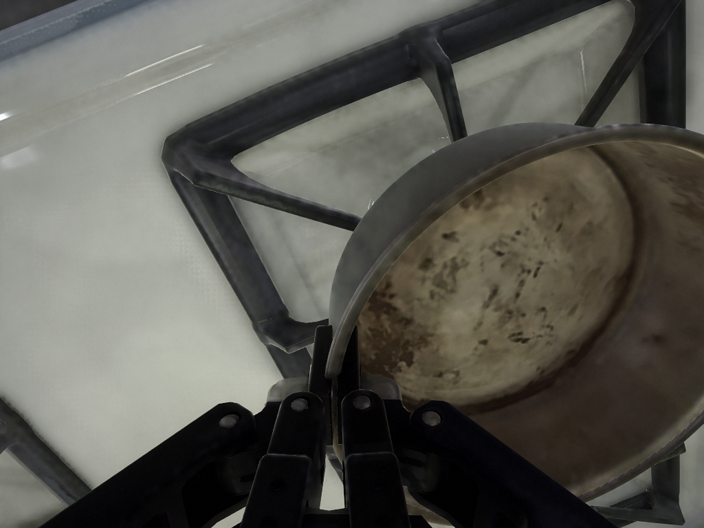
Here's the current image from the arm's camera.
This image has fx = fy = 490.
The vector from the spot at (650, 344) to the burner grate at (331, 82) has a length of 187 mm.
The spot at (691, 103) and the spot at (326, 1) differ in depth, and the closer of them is the spot at (326, 1).
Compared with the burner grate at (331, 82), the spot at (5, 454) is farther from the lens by 99 mm.
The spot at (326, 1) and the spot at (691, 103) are 210 mm apart.
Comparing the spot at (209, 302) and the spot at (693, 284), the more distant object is the spot at (209, 302).
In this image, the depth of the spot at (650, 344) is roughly 223 mm.
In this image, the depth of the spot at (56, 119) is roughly 215 mm.
